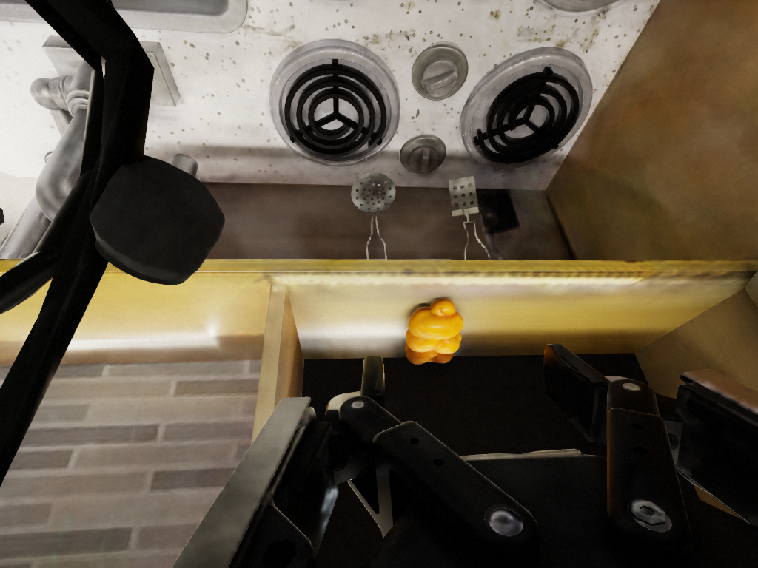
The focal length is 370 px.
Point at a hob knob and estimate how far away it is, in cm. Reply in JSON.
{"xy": [427, 160], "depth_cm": 42.3}
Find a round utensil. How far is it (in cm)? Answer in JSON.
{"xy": [360, 197], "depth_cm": 38.7}
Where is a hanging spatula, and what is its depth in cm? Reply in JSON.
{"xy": [462, 181], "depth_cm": 39.6}
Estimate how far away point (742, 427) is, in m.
0.09
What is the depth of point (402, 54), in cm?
34.5
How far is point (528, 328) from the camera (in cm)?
28.7
